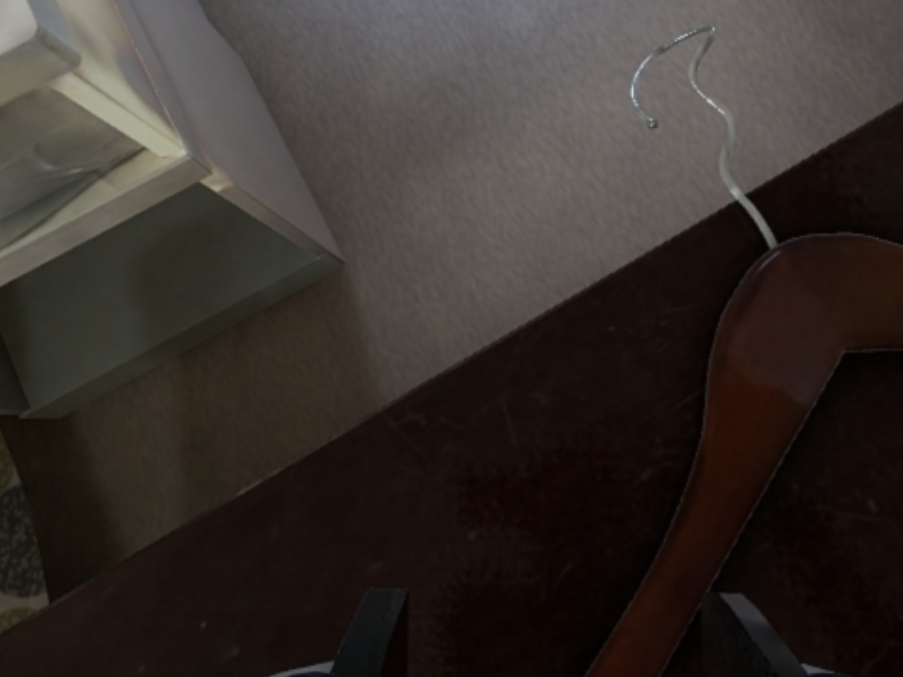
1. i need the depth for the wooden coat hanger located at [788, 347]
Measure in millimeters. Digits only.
281
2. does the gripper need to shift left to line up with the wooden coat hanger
Nope.
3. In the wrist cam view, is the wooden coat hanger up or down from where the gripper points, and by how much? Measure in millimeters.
up by 45
